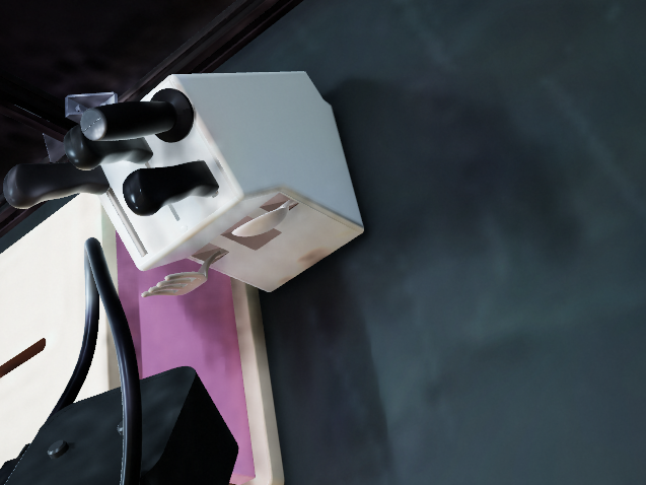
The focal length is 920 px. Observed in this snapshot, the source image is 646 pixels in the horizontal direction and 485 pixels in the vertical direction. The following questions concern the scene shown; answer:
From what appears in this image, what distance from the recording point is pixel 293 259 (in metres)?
0.485

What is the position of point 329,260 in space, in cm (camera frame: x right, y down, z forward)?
(0.3, 1.0, 49.5)

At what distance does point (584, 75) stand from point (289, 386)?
8.40 inches

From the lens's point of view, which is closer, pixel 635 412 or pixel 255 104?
pixel 635 412

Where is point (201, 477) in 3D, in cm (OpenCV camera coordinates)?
(-2.8, 5.4, 20.9)

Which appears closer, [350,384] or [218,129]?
[218,129]

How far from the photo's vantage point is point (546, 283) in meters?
0.405

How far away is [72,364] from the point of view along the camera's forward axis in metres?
0.424

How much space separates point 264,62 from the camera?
0.589m

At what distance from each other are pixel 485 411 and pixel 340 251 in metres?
0.128

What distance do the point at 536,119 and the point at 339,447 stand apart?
7.25 inches

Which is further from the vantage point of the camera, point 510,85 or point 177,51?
point 177,51

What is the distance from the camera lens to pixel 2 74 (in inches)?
24.09

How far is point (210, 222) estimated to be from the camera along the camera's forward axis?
0.410 meters

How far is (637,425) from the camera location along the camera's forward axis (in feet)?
1.178

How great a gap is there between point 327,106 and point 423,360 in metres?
0.164

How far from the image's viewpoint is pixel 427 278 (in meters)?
0.448
